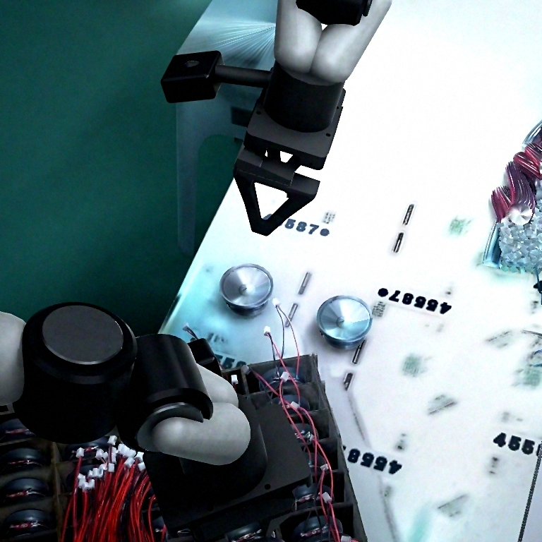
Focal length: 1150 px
**Question:** What distance separates the spot at pixel x=446, y=519 from the camera? Answer in feet. Just the number.
**Answer:** 3.3

**Question:** Let me know the depth of the small loudspeaker at x=294, y=373. Answer in feet. Just the number.
**Answer:** 3.5

**Question:** Is the spot at pixel x=513, y=304 nearer the camera than the spot at pixel x=117, y=104, or is it the reverse?
**Answer:** spot at pixel x=513, y=304

**Question:** What's nearer the camera in this picture, the spot at pixel x=391, y=274 or the spot at pixel x=8, y=116?
**Answer:** spot at pixel x=391, y=274

**Question:** how far the spot at pixel x=27, y=110 from the small loudspeaker at x=294, y=373
Answer in feet. Just the number.
**Answer:** 5.1

**Question:** Please tell me the depth of the spot at pixel x=226, y=34 as seen from the camera. Answer in feet. Just the number.
**Answer:** 6.1

**Question:** From this vantage point, how far off is the spot at pixel x=27, y=110? Answer in feet. Just the number.
**Answer:** 8.0

